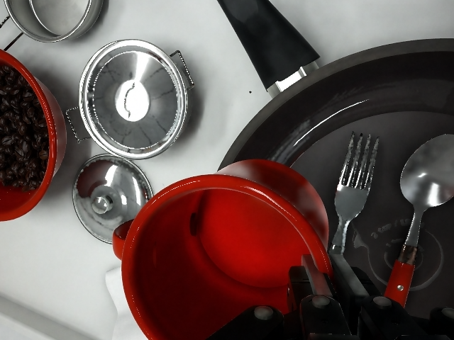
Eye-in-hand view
The red bowl @ (10,205), relative to the gripper: left side or right side?
a: left b: right
a
Please say distance from gripper finger tip until the spoon @ (432,186).
a: 0.060 m b: 0.178 m c: 0.104 m
b
In the end effector's frame, what displacement reaches the silver pot @ (83,74)?
a: 0.168 m left, 0.093 m up and 0.185 m forward b: 0.168 m right, 0.093 m down and 0.185 m forward c: 0.168 m left, 0.093 m down and 0.185 m forward d: 0.168 m right, 0.093 m up and 0.185 m forward
a
Does the end effector need a leftward or rightward shift to align with the round silver cookware @ (133,107)?
a: right b: left
b
how much further forward from fingertips to the round silver cookware @ (133,107)
a: 0.169 m b: 0.339 m
a
right of the claw: the fork @ (353,197)?
a: No b: Yes
b
